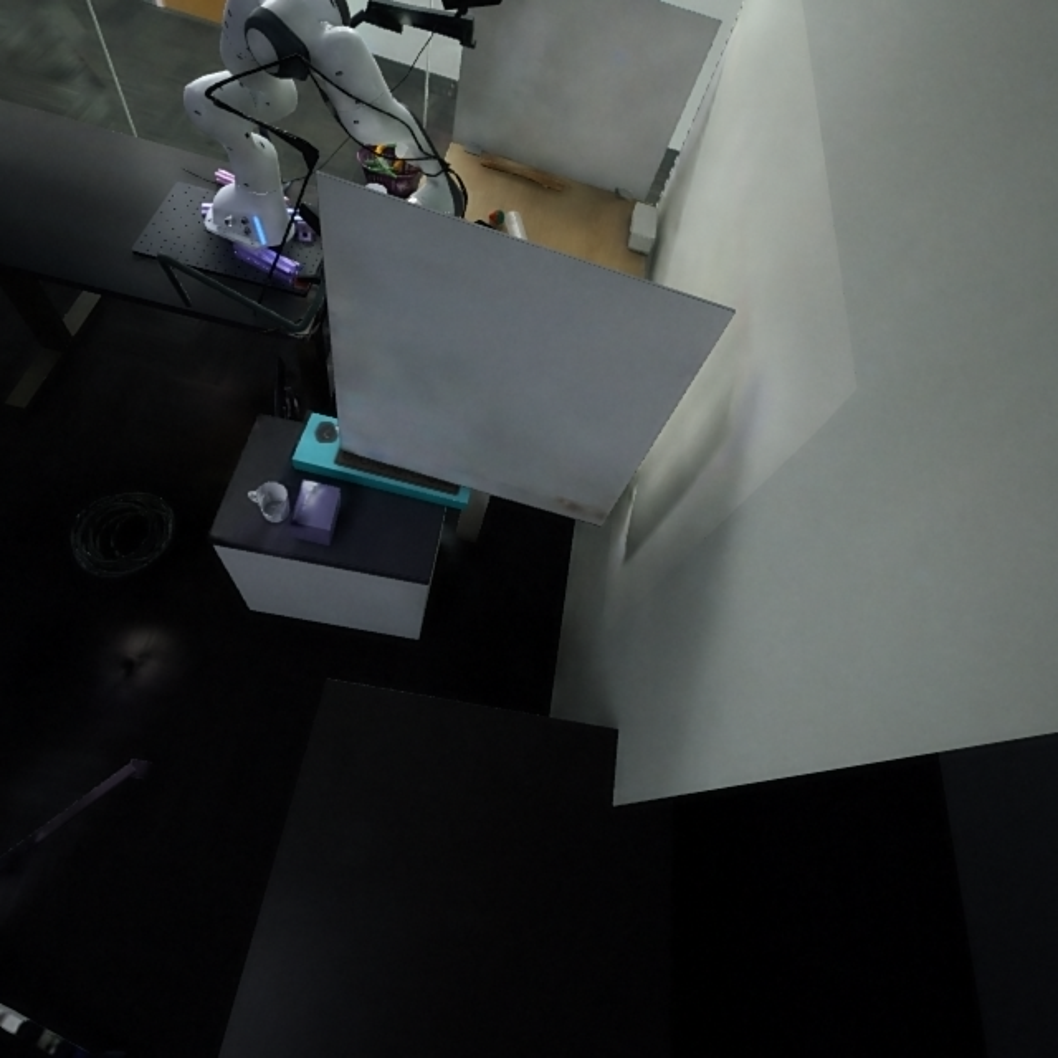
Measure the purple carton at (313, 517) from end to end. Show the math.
Real size ≈ 14.3 cm
Opposite edges: (308, 540), (322, 484)
Apparent size = √((322 - 308)² + (540 - 484)²) = 58 px
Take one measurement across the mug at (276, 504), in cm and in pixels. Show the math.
Real size ≈ 9.8 cm
Opposite edges: (261, 485), (287, 517)
Apparent size = √((287 - 261)² + (517 - 485)²) = 41 px
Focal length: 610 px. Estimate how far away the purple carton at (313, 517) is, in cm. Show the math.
Depth = focal length · real size / apparent size = 610 · 14.3 / 58 = 150.4 cm
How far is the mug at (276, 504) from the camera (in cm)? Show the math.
Depth = focal length · real size / apparent size = 610 · 9.8 / 41 = 145.8 cm
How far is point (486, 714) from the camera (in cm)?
127.8
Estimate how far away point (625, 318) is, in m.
1.095
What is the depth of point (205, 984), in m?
1.551
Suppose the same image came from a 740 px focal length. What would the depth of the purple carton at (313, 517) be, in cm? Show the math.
Depth = focal length · real size / apparent size = 740 · 14.3 / 58 = 182.4 cm
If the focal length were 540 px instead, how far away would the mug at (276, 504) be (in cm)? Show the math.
Depth = focal length · real size / apparent size = 540 · 9.8 / 41 = 129.1 cm
